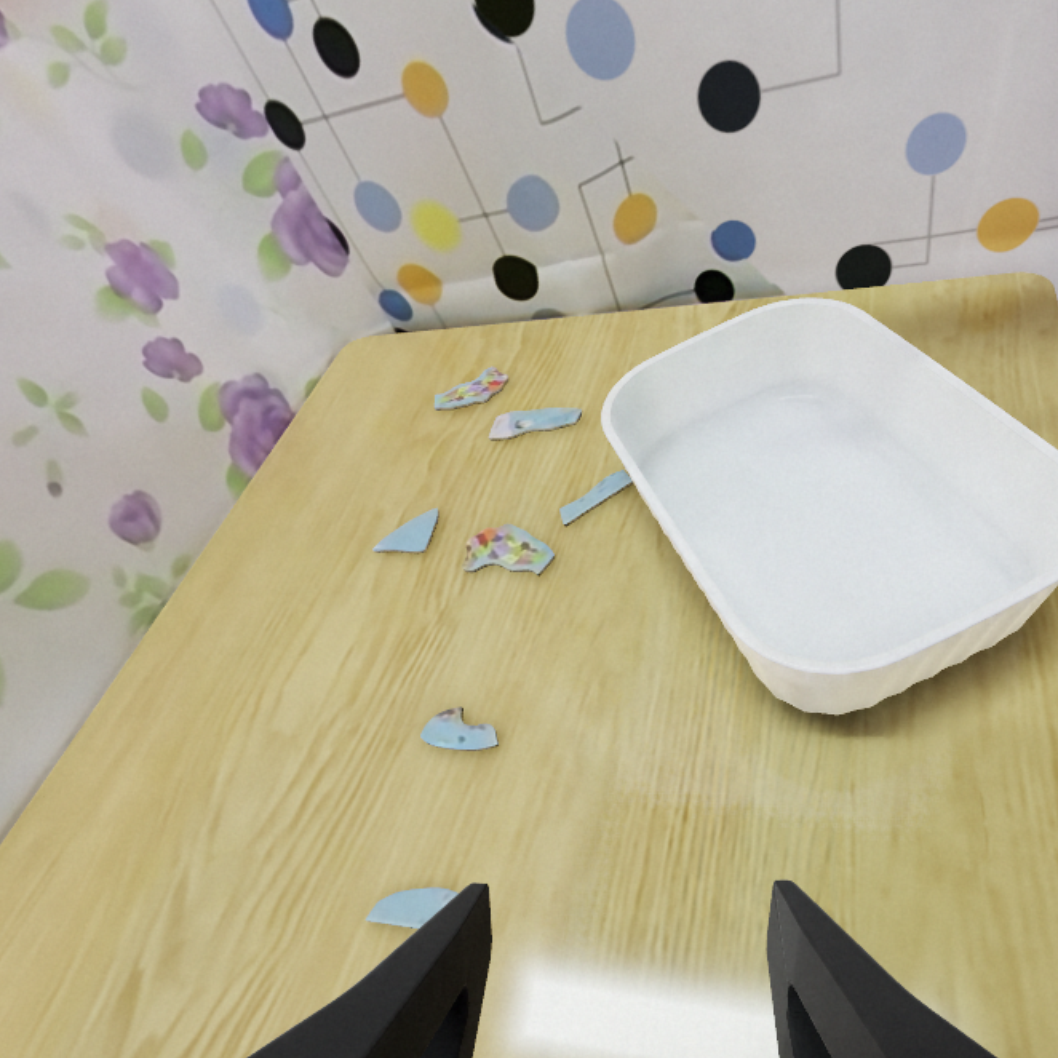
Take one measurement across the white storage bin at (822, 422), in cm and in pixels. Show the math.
Physical size ≈ 17.1 cm
Opposite edges: (697, 581), (984, 397)
Size in the image = √((984 − 697)² + (581 − 397)²) = 341 px
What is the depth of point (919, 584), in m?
0.345
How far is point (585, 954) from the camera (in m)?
0.287
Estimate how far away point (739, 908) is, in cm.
28.3
